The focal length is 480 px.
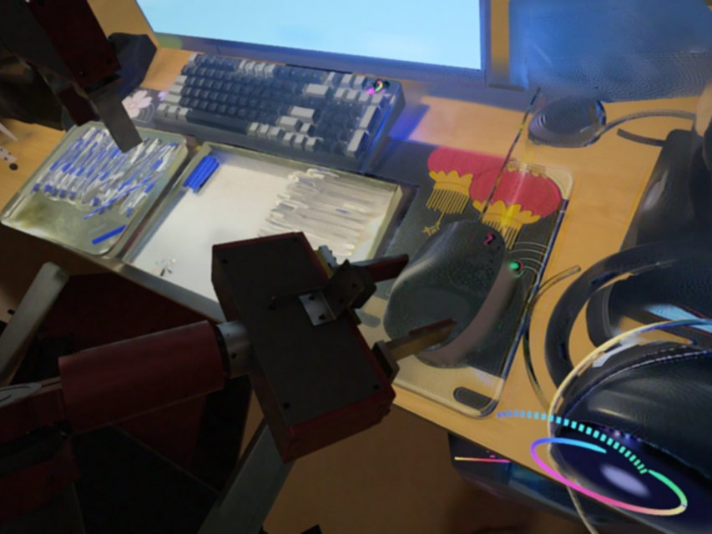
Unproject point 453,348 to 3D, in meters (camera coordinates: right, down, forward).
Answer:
(0.095, 0.078, 0.453)

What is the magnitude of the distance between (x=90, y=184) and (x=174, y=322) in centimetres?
47.1

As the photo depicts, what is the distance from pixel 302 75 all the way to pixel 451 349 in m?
0.446

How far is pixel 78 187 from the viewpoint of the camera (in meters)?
0.724

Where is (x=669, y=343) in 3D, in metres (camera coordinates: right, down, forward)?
(0.237, 0.058, 0.346)

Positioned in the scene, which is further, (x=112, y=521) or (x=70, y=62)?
(x=112, y=521)

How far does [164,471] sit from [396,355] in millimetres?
626

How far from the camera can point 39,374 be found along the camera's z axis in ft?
3.751

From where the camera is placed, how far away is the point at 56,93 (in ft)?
1.783

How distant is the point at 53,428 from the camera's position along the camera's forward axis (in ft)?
0.940

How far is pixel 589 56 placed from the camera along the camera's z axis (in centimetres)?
52.4

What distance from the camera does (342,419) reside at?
0.294 m

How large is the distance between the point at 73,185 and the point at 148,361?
570 millimetres

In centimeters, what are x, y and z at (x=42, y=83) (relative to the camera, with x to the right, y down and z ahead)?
(-52.2, -30.8, 82.6)

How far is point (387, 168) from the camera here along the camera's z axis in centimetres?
59.5

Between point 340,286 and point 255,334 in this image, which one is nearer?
point 255,334

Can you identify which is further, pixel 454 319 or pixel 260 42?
pixel 260 42

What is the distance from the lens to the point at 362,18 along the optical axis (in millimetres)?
580

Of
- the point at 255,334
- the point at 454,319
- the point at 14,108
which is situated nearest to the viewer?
the point at 255,334

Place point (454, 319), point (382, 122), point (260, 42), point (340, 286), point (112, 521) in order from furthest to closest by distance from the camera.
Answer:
point (112, 521) → point (260, 42) → point (382, 122) → point (454, 319) → point (340, 286)

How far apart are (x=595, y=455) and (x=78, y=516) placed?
0.339 metres

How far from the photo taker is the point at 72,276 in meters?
1.305

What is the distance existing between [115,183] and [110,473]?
1.584ft
